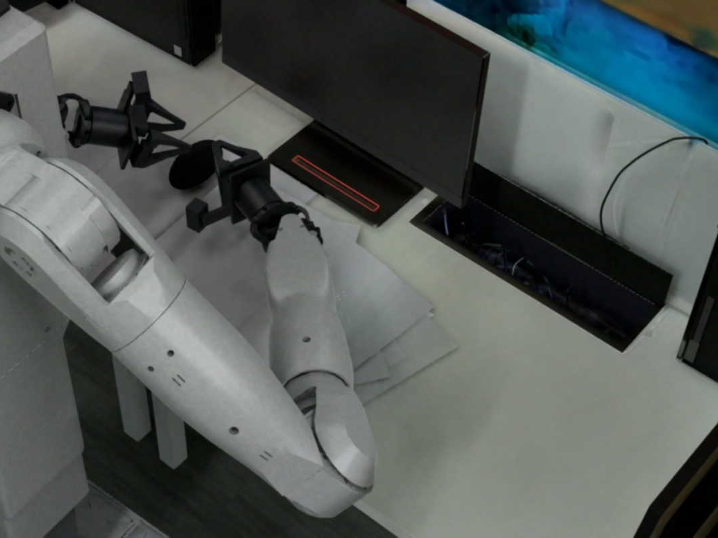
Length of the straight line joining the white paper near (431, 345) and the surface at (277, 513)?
About 3 feet.
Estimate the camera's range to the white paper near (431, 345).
About 7 feet.
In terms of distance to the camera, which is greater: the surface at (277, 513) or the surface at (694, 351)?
The surface at (277, 513).
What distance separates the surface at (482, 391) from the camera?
About 7 feet.
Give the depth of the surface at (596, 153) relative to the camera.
About 7 feet.
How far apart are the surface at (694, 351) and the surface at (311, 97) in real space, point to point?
About 2 feet.
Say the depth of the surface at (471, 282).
About 7 feet.
